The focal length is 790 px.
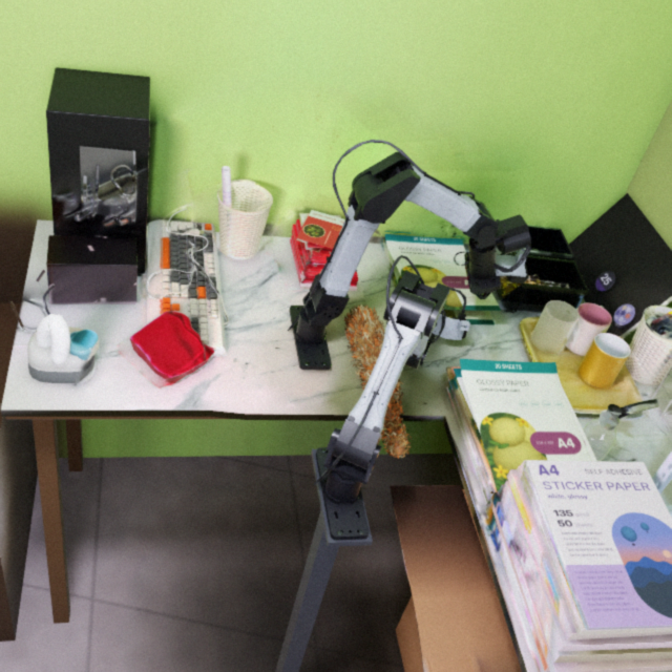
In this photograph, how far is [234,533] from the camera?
2.398 m

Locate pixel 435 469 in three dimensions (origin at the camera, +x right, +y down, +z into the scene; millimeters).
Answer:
(342, 462, 2731)

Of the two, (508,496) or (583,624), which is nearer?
(583,624)

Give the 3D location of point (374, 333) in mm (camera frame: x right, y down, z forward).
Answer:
(84, -6, 1731)

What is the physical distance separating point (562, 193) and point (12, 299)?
57.48 inches

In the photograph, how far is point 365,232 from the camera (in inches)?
61.53

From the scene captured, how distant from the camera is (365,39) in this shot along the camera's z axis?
1.718 metres

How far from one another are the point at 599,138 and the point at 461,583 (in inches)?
44.94

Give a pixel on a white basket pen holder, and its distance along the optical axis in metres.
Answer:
(245, 217), 1.830 metres

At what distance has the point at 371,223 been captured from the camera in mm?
1544

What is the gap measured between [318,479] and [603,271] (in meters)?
1.047

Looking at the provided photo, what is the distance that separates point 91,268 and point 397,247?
2.611ft

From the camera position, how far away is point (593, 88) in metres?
1.892

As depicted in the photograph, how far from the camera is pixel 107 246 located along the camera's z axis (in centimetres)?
169.3

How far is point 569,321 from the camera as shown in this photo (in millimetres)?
1887

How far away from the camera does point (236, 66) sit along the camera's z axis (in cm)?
171.4

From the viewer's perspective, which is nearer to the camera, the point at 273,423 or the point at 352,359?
the point at 352,359

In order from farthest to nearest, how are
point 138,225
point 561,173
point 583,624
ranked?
point 561,173 > point 138,225 > point 583,624
